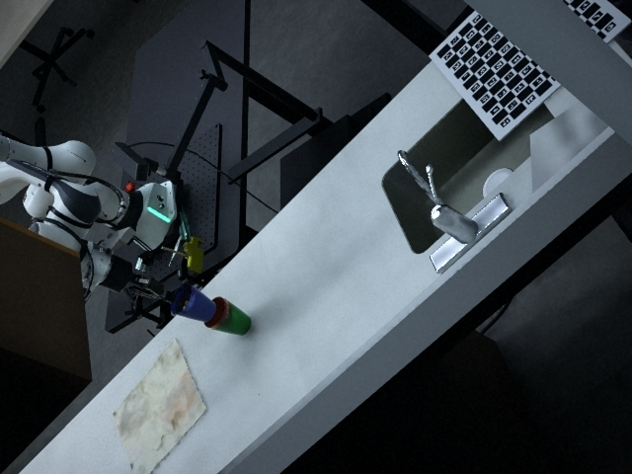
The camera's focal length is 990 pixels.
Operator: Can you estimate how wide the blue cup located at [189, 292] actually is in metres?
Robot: The blue cup located at [189, 292]: about 0.07 m.
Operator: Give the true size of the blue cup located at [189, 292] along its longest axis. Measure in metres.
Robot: 0.10 m or so.
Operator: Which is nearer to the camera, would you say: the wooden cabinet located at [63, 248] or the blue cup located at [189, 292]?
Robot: The wooden cabinet is the nearer one.
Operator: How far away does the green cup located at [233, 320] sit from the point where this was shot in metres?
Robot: 2.32 m.
